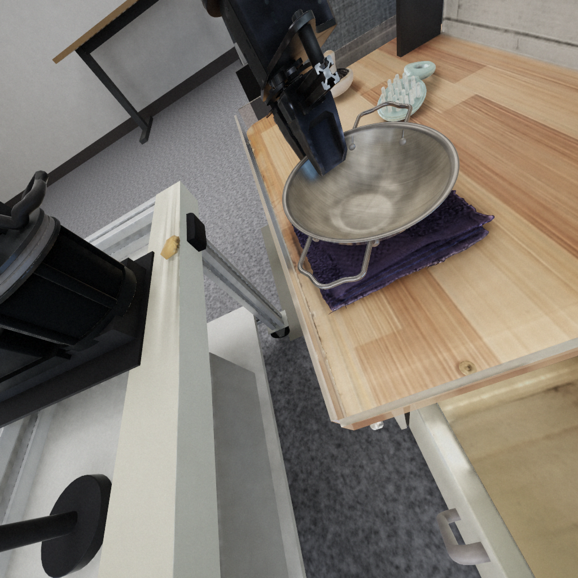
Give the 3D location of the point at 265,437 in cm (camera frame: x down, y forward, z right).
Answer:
(27.9, 46.9, -4.4)

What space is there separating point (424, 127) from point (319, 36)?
0.079 m

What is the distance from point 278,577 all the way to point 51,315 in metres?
0.435

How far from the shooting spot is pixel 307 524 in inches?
20.98

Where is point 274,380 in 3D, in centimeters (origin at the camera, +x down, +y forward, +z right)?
(26.5, 72.1, -4.2)

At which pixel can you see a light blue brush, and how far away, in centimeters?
(407, 90), 22.9 centimeters

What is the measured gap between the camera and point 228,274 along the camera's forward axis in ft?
1.604

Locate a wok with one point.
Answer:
(418, 167)

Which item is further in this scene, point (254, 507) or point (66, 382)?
point (254, 507)

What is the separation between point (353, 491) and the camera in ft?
1.740

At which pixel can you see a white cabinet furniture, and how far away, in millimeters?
[477, 509], 152 millimeters

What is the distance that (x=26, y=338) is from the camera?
0.673 feet

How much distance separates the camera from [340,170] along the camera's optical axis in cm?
18.4

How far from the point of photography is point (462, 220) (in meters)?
0.153

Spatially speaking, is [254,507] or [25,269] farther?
[254,507]

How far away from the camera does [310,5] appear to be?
135mm

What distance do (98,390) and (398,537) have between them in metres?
0.584

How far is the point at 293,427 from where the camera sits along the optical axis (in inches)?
25.19

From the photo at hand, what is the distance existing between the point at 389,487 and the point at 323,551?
18.3 cm

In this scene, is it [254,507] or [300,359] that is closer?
[254,507]
